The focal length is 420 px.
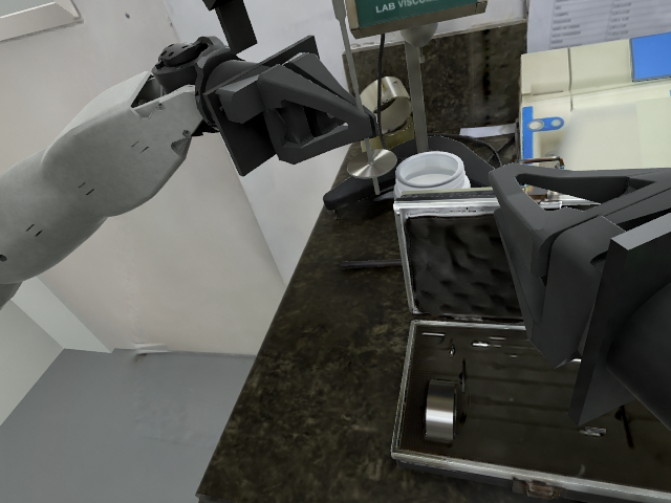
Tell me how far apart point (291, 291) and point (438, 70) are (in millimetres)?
442

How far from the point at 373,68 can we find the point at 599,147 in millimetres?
370

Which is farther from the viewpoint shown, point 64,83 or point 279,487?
point 64,83

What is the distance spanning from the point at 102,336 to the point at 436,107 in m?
1.69

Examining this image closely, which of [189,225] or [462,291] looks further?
[189,225]

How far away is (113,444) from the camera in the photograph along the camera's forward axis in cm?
149.5

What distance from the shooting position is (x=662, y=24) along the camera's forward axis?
57.6 centimetres

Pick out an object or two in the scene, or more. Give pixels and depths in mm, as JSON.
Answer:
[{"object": "disc spindle", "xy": [379, 166], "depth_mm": 279}, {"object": "short silver cylinder", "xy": [441, 392], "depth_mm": 331}, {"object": "paper slip", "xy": [492, 131], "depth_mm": 709}, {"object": "black pen", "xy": [362, 264], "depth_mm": 532}]

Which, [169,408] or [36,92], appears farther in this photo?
[169,408]

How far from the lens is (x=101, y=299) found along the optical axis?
1.57m

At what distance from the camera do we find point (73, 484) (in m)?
1.42

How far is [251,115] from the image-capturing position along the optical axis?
28.3cm

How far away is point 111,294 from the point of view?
1.54 m

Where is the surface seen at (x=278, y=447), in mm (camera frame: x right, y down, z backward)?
(-52, 181, -386)

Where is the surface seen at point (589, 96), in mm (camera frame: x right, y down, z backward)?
(336, -205, -557)

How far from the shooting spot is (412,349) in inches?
15.41

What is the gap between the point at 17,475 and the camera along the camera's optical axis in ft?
4.90

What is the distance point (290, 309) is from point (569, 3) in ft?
1.86
